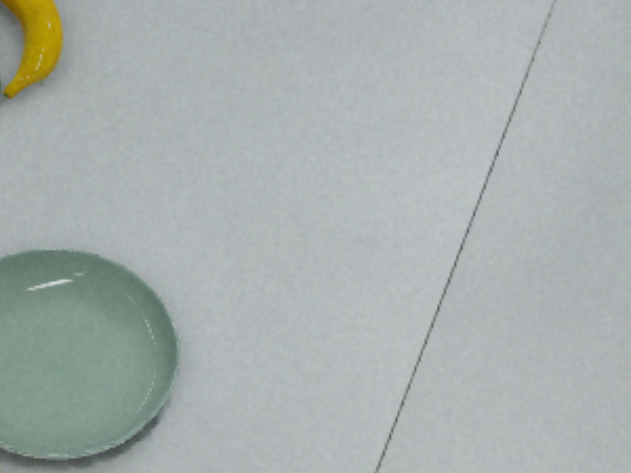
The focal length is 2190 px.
Operator: Guess how far the green plate at pixel <17, 333> is from the lens. Answer in m. Tell me briefly.
Robot: Around 1.80 meters.
Operator: I'd like the distance from the camera to the point at <26, 310>. Answer in m. Tell me briefly.
Robot: It's 1.81 meters away.
Operator: Can you estimate how far the point at <285, 314> is from the point at <404, 453> (m)? Tell me briefly.
Robot: It comes to 0.16 meters.
Operator: Can you tell how far the point at <22, 364> is from the camera (m)? Tell me briefly.
Robot: I'd estimate 1.78 meters.
